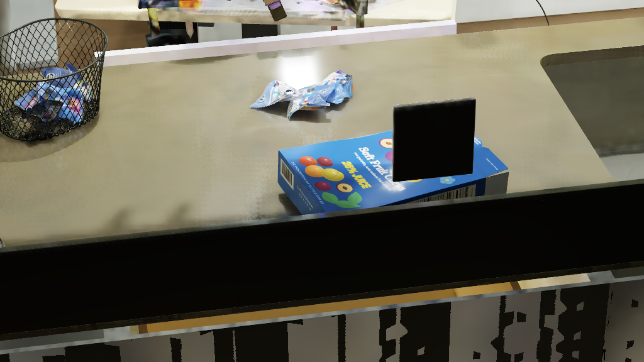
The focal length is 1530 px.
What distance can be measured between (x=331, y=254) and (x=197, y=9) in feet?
2.97

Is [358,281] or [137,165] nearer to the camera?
[358,281]

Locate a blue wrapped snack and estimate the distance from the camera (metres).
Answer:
[309, 102], 2.203 metres

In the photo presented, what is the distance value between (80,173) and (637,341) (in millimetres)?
774

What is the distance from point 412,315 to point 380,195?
0.509 ft

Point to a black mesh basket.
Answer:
(21, 139)

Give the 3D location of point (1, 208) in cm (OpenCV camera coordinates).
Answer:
(-42.0, 3.7, 201.2)

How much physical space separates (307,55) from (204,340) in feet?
2.12

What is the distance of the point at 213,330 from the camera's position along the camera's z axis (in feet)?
6.08

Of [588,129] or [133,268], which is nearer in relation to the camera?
[133,268]

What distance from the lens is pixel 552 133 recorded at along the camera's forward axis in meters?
2.16

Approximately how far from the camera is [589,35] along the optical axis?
2412mm

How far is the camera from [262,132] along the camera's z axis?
217.1 cm

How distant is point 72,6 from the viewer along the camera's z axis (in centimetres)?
263.6

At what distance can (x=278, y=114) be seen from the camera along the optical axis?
2214 millimetres

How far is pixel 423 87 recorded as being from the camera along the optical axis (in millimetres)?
2277

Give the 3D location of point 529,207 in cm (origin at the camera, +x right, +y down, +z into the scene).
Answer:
(24.8, 3.2, 183.2)

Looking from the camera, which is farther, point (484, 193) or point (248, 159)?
point (248, 159)

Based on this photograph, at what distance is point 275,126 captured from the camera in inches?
85.98
